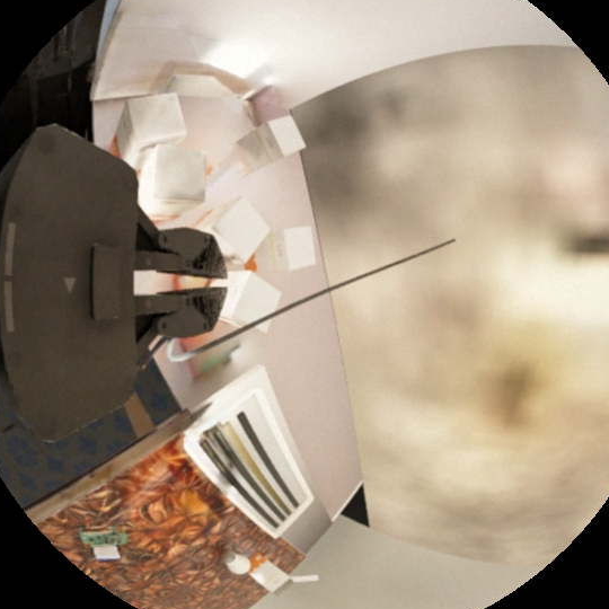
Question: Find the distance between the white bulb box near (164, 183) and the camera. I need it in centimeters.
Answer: The camera is 16.2 centimeters from the white bulb box near (164, 183).

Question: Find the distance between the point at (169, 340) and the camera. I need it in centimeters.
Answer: The camera is 17.5 centimeters from the point at (169, 340).

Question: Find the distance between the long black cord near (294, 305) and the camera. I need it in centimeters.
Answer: The camera is 22.5 centimeters from the long black cord near (294, 305).

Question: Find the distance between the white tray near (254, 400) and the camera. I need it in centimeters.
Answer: The camera is 30.8 centimeters from the white tray near (254, 400).

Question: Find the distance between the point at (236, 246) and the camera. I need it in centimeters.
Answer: The camera is 22.4 centimeters from the point at (236, 246).

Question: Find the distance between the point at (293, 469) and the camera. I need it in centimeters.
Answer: The camera is 37.3 centimeters from the point at (293, 469).

